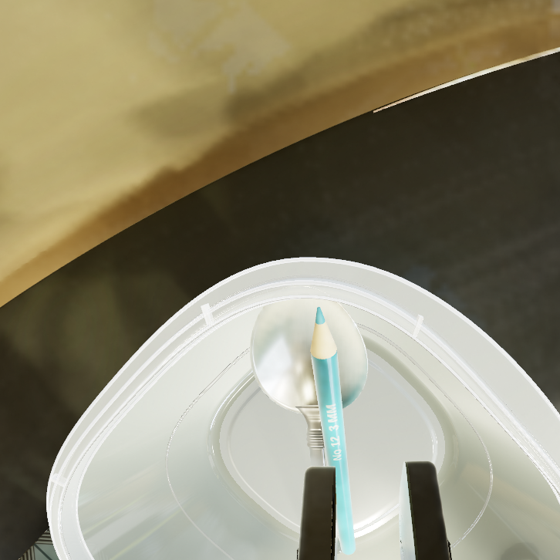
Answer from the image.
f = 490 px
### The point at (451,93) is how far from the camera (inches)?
7.5 inches

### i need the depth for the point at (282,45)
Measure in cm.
14.5 centimeters

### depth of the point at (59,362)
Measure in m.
0.232 meters

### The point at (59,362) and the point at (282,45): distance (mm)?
182 millimeters

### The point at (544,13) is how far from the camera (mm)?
179 millimeters

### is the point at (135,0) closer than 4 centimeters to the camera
No

